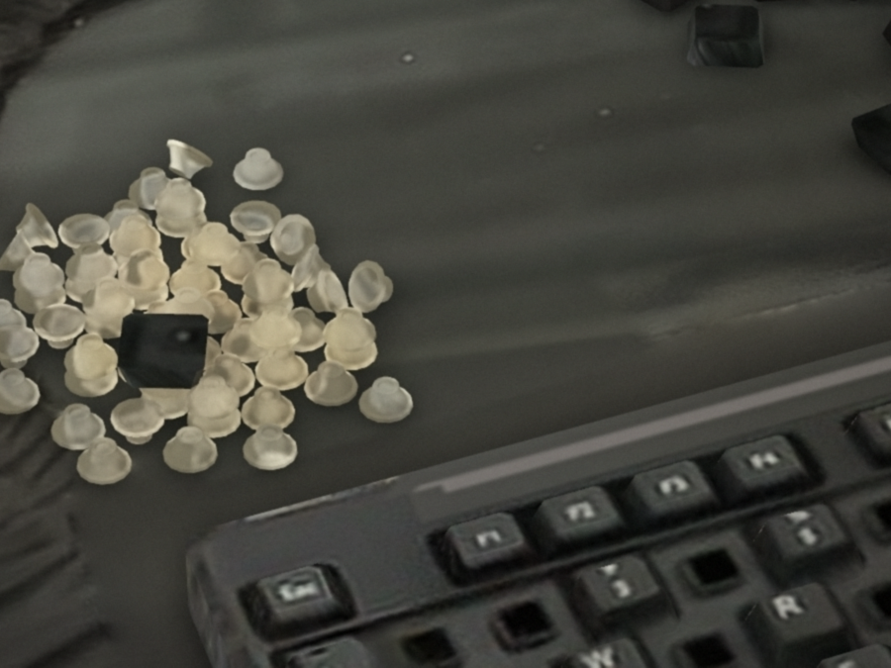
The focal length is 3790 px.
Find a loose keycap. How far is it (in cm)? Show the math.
Location: (147, 365)
Edge pixels: (118, 349), (205, 352)
Size in the image = √((205 − 118)² + (352 − 349)²) = 87 px
Actual size ≈ 1.7 cm
Distance = focal length × actual size / size in the image = 3790 × 1.7 / 87 = 74.1 cm
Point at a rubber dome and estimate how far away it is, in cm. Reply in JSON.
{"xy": [211, 395], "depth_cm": 75.6}
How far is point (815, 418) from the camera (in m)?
0.74
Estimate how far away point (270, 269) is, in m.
0.79
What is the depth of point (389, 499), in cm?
72.5
